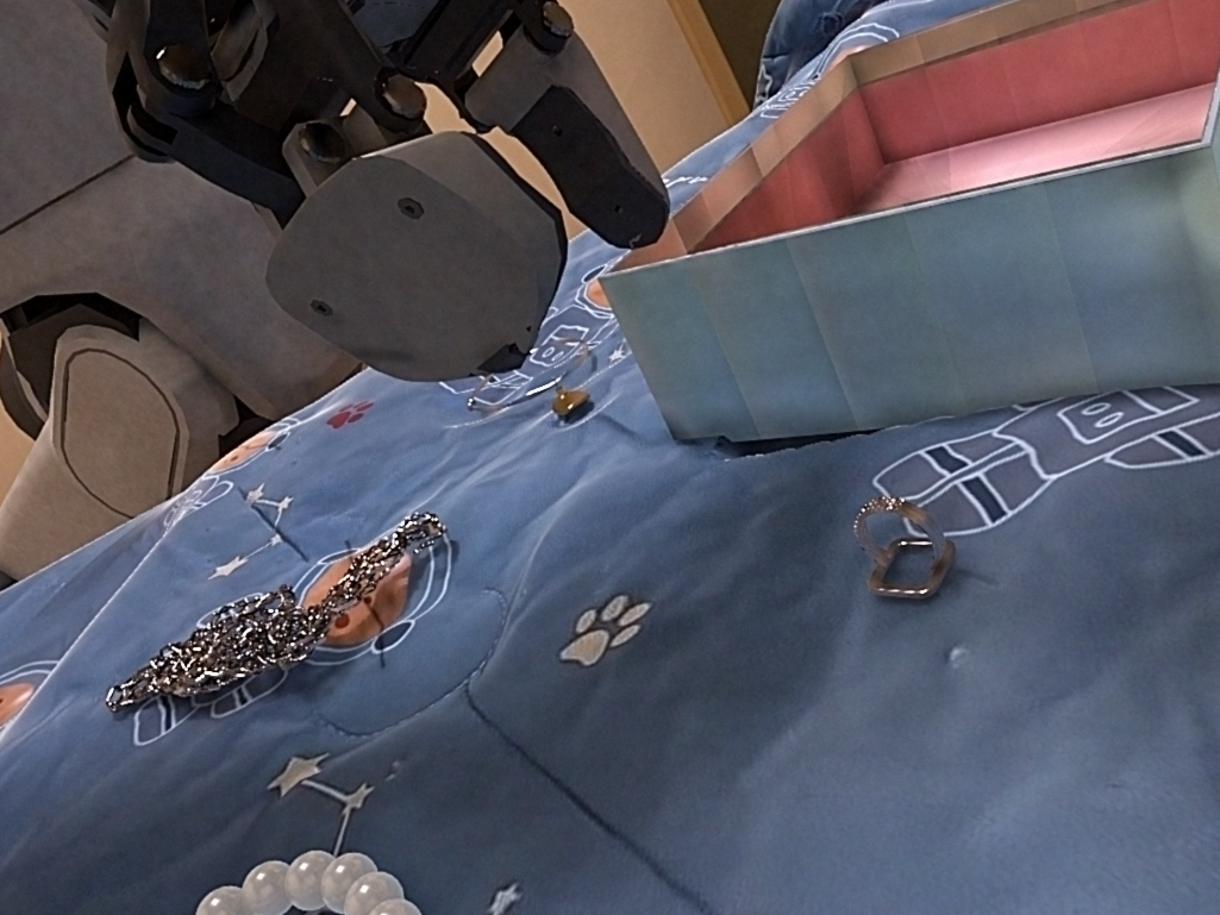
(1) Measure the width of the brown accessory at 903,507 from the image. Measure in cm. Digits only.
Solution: 1.9
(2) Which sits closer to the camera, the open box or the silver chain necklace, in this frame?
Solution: open box
